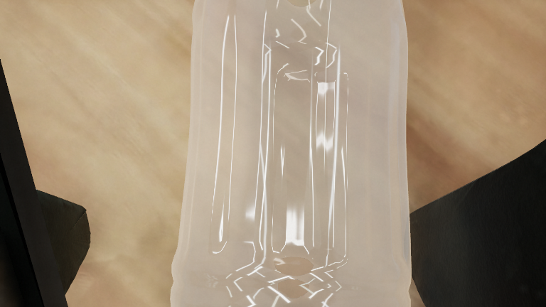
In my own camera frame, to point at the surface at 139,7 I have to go up.
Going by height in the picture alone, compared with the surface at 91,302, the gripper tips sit higher.
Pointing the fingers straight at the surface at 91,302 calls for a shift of 0.053 m left and 0.044 m down.
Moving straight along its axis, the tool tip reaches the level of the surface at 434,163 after 0.027 m.
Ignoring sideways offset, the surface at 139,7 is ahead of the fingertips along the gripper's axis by 0.073 m.
